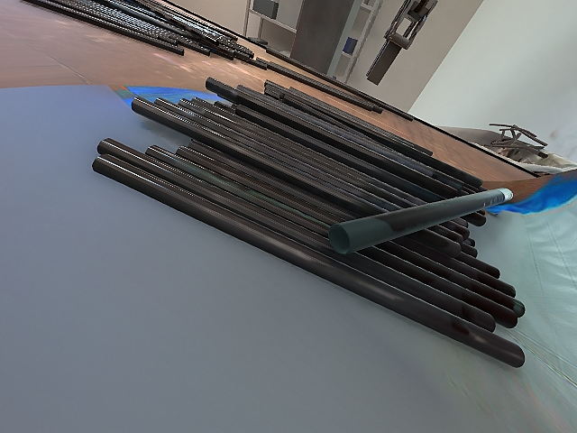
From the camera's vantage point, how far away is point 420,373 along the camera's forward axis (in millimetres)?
89

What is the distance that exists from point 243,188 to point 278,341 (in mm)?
79

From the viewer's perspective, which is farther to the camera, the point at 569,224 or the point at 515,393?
the point at 569,224

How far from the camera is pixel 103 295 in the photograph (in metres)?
0.073

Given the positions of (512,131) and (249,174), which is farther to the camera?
(512,131)

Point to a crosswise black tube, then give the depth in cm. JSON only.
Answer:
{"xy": [398, 223], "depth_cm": 10.9}

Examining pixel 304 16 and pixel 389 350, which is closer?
pixel 389 350

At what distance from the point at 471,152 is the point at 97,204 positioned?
586 mm

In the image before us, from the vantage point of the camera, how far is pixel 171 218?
101 millimetres

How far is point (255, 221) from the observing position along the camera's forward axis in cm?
11.1

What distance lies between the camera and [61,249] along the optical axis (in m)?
0.078

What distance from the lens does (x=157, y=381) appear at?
6.3 centimetres

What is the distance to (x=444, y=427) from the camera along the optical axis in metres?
0.079

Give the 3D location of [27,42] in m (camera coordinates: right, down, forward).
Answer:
(-0.227, -0.151, 0.185)

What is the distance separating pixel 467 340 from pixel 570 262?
0.154m

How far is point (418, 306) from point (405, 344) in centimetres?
1.9

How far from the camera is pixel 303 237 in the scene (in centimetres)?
11.1

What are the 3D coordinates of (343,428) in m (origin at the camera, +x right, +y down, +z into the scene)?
(0.018, 0.068, 0.068)
